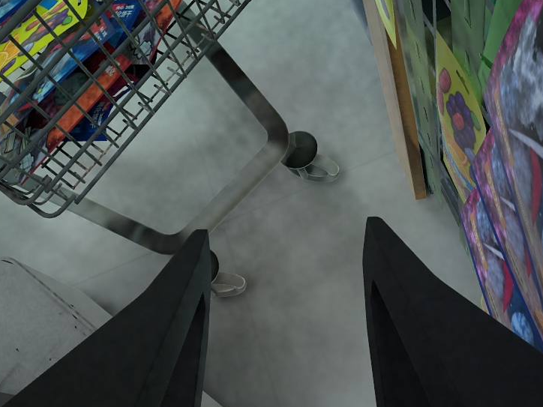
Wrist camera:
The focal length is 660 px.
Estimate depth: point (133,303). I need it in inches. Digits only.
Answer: 4.5
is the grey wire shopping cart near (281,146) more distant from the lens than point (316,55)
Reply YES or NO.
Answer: NO
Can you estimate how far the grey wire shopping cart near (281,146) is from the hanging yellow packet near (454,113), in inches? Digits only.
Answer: 16.8
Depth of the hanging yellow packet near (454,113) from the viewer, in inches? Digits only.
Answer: 21.7
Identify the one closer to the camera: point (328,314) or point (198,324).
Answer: point (198,324)
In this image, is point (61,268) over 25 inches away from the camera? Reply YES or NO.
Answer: YES
